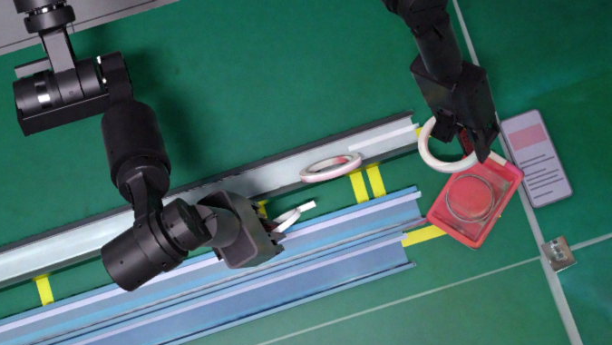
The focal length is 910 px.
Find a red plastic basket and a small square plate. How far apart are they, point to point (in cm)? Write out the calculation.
Red plastic basket: pixel (502, 172), depth ≈ 148.4 cm
Small square plate: pixel (555, 250), depth ≈ 147.4 cm
Difference across the image ≈ 15.0 cm
Depth difference = 148.4 - 147.4 = 1.0 cm
Straight-line distance = √(difference across the image² + depth difference²) = √(15.0² + 1.0²) = 15.0 cm
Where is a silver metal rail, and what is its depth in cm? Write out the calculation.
Location: (18, 270)
Opposite edges: (16, 240), (30, 282)
Apparent size = √((30 - 16)² + (282 - 240)²) = 44 px
Physical size ≈ 7.2 cm
Depth = focal length · physical size / apparent size = 910 · 7.2 / 44 = 148.9 cm
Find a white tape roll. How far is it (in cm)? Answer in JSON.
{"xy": [428, 124], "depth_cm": 139.0}
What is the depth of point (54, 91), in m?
1.172
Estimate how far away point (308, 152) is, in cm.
151.1
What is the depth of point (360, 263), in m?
1.482
